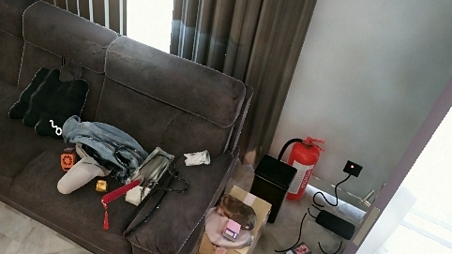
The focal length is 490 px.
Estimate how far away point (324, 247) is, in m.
2.85
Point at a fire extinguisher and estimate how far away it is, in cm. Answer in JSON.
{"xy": [304, 150], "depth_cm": 281.2}
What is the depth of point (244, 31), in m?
2.56
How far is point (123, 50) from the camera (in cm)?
255.5
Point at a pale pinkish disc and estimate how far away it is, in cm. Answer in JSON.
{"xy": [215, 223], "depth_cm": 239.3}
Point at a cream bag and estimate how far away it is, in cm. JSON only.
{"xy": [137, 190], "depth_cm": 234.5}
